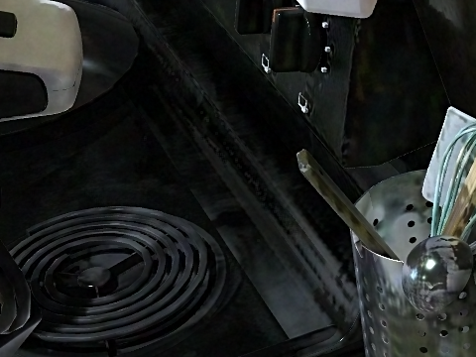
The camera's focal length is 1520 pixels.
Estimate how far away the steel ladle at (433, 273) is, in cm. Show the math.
True size ≈ 5.4 cm
Endpoints: (408, 299), (465, 242)
Size in pixels = √((465 - 408)² + (299 - 242)²) = 81 px
Depth = focal length · true size / size in pixels = 1520 · 5.4 / 81 = 101.3 cm
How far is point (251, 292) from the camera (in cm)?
128.3
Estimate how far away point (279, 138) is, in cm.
142.6
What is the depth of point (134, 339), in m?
1.25
